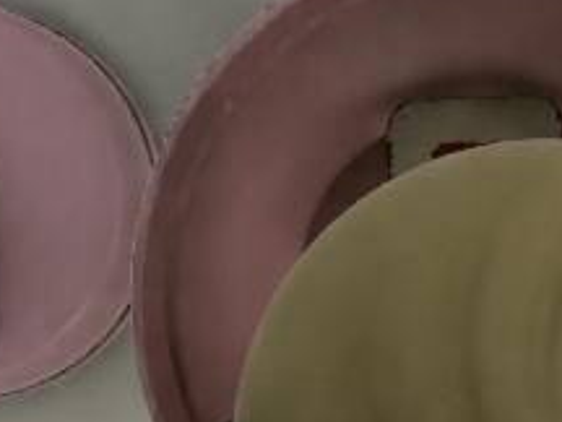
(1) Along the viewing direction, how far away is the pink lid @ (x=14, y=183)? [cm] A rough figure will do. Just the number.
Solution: 29
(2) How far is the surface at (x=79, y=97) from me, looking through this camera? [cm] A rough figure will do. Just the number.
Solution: 29
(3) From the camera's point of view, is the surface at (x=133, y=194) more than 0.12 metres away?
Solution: Yes
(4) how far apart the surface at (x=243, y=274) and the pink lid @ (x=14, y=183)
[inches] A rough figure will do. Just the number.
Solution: 4
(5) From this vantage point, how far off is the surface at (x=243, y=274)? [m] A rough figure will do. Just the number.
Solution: 0.21
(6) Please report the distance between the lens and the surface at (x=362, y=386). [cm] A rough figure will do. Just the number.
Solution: 8
